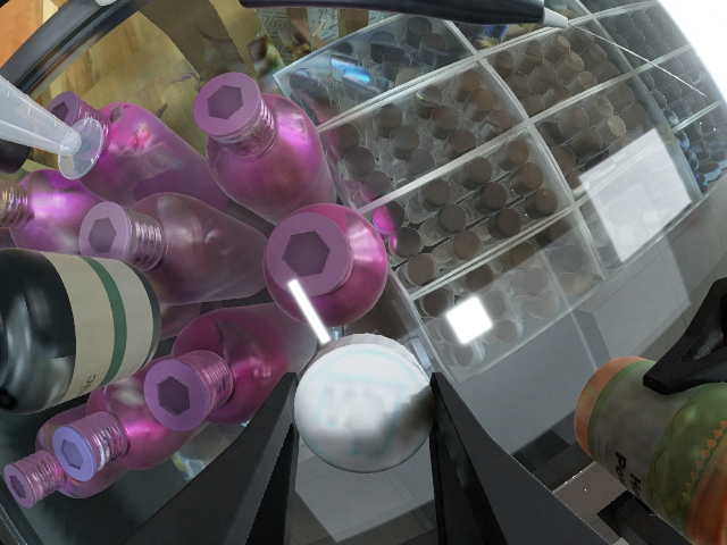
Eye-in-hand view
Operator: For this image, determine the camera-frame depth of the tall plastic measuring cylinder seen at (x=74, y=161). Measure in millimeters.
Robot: 135 mm
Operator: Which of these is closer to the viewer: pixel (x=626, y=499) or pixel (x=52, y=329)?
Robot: Pixel (x=52, y=329)
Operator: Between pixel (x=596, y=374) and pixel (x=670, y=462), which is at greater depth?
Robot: Pixel (x=596, y=374)
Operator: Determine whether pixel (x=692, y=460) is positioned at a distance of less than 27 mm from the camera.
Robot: No
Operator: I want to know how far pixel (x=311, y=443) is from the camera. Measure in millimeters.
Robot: 101 mm
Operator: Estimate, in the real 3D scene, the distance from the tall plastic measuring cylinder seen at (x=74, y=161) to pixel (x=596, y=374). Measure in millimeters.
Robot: 254 mm
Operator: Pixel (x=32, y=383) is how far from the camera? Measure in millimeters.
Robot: 68 mm
